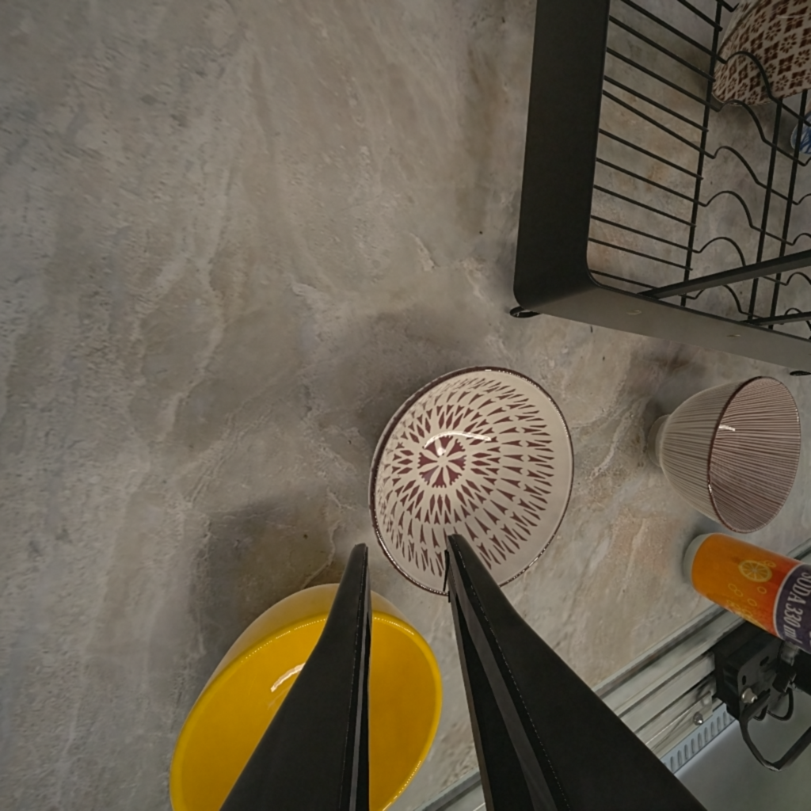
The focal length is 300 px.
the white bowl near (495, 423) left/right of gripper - Right.
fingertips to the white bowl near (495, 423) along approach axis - 9.3cm.
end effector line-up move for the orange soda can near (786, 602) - Right: 29.3cm, down: 15.1cm.
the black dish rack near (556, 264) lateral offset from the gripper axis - Right: 8.4cm.
